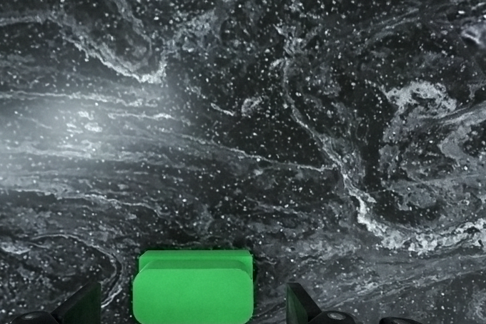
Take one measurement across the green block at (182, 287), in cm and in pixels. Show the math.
True span ≈ 6.0 cm
Opposite edges: (132, 287), (253, 287)
Span in pixels = 253 − 132 = 121 px
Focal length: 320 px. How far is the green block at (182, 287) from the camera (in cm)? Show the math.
Depth = focal length × true span ÷ span in pixels = 320 × 6.0 ÷ 121 = 15.9 cm
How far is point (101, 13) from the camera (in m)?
0.199
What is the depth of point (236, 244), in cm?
19.5
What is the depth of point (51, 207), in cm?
19.5
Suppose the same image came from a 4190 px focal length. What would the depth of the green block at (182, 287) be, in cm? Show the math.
Depth = focal length × true span ÷ span in pixels = 4190 × 6.0 ÷ 121 = 207.8 cm
